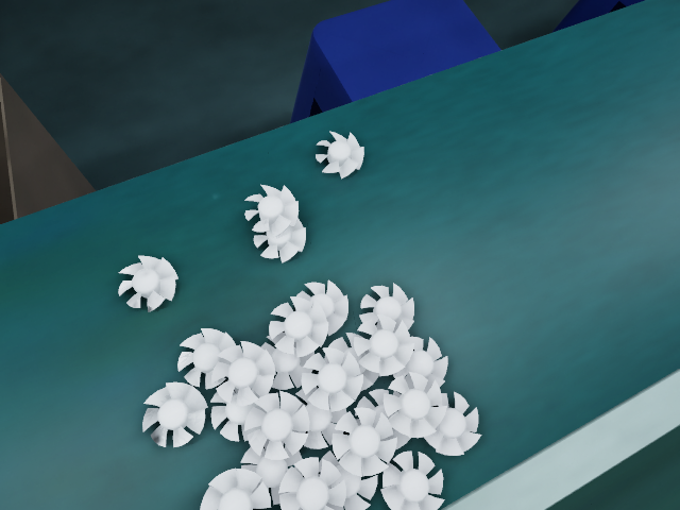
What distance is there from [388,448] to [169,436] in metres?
0.16

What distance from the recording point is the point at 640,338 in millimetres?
399

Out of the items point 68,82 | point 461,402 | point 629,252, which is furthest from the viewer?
point 68,82

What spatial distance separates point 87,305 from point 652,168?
0.53m

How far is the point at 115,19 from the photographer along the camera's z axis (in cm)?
143.7

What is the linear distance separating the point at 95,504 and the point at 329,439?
0.17 meters

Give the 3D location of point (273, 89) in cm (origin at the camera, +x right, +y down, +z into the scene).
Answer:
(-19.4, -48.4, 138.0)

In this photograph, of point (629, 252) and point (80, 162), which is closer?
point (629, 252)

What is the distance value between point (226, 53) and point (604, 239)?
1289mm

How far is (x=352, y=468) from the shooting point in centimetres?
32.2

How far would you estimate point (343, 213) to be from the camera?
0.42m

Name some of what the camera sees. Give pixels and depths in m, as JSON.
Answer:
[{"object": "white fan wheel", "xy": [157, 275], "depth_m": 0.375}]

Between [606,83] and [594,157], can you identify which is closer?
[594,157]

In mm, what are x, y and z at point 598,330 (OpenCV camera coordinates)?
(219, 64, 399)

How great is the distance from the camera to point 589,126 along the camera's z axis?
1.576 ft

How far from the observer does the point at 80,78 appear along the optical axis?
53.03 inches

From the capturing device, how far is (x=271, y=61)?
4.657 ft

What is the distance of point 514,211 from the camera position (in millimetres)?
437
